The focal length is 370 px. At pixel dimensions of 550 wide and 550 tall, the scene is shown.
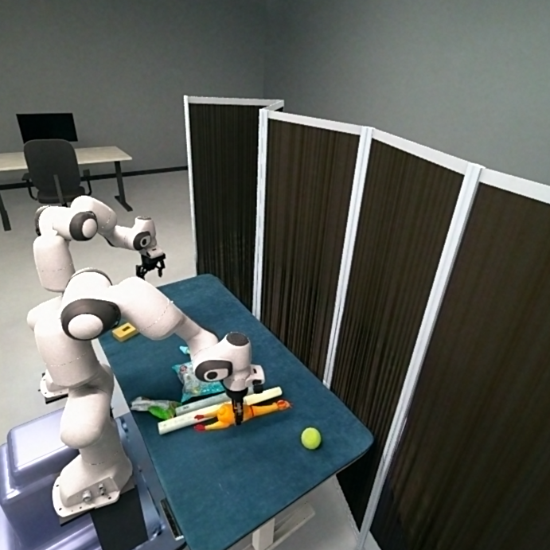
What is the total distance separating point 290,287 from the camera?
1.827 metres

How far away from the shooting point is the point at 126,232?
1678 millimetres

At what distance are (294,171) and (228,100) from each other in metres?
0.687

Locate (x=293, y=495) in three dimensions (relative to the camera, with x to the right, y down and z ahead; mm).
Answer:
(59, 694, 1198)

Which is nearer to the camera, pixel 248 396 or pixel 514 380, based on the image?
pixel 514 380

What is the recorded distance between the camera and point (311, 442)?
1.304 meters

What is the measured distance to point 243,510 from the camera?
1154mm

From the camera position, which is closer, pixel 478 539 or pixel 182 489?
pixel 478 539

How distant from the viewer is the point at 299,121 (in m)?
1.453

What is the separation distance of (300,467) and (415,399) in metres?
0.455

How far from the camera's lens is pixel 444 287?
0.962 m

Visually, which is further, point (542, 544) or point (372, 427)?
point (372, 427)

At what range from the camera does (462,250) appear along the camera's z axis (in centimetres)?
89.5

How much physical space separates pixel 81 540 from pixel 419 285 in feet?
4.862

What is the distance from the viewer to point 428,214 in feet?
3.314

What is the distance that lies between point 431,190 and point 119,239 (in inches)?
51.61

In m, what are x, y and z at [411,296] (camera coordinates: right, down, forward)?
(0.416, 0.064, 1.123)
